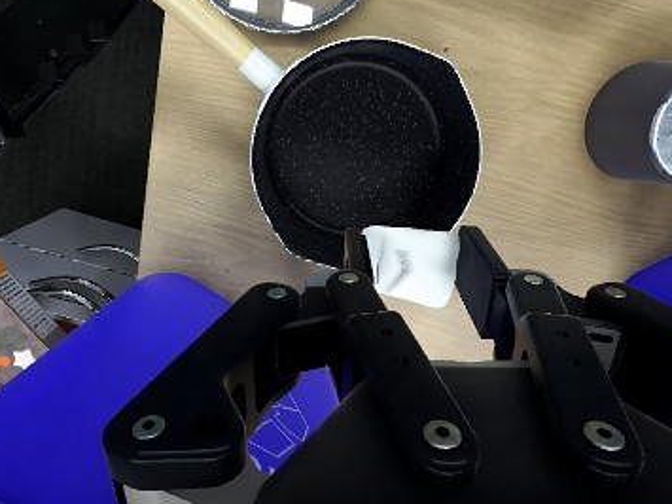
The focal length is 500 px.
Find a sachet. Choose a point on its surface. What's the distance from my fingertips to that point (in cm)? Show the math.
Where the fingertips would meet: pixel (409, 250), depth ≈ 17.4 cm
Sachet: pixel (432, 277), depth ≈ 16.9 cm
Forward = object depth − fingertip depth = 16.9 − 17.4 = -0.5 cm
Right of the fingertips ≈ 0.7 cm
Down from the fingertips ≈ 0.9 cm
Distance = √(forward² + right² + down²) = √((-0.5)² + 0.7² + 0.9²) = 1.2 cm
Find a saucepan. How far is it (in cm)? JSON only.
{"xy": [396, 135], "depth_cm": 42.3}
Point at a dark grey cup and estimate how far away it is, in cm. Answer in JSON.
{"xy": [640, 84], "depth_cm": 37.7}
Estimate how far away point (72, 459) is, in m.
0.205
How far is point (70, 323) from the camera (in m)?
0.712
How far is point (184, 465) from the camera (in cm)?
7.9
